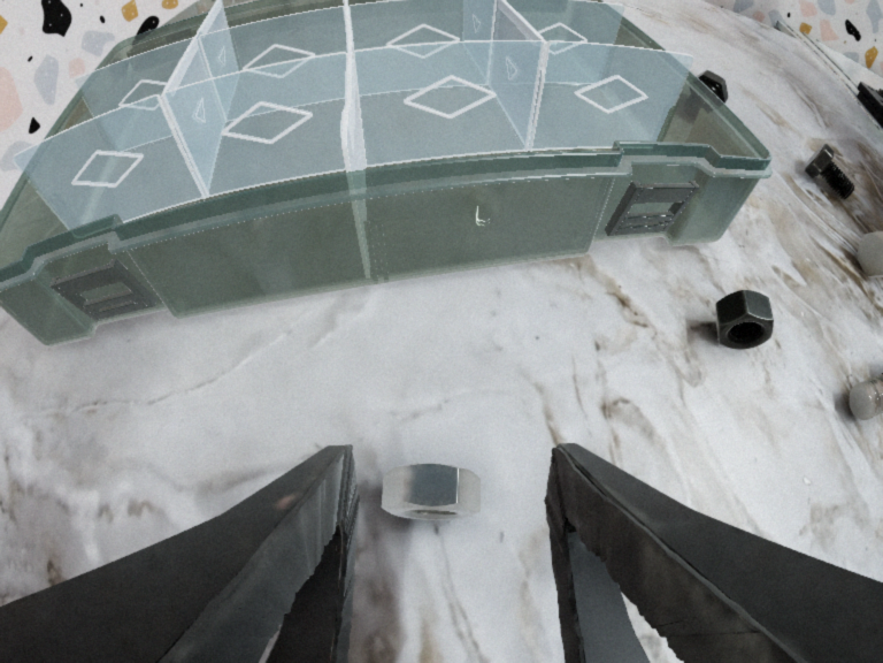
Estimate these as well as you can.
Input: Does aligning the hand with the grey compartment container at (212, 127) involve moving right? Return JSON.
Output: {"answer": false}
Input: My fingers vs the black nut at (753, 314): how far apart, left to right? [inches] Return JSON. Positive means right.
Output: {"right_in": 4.0}
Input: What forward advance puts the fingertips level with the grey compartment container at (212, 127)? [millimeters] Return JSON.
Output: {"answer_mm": 104}
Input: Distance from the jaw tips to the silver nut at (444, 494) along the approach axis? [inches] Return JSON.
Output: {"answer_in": 0.6}
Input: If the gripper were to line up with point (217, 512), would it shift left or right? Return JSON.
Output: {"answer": "left"}
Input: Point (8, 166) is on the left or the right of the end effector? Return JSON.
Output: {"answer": "left"}
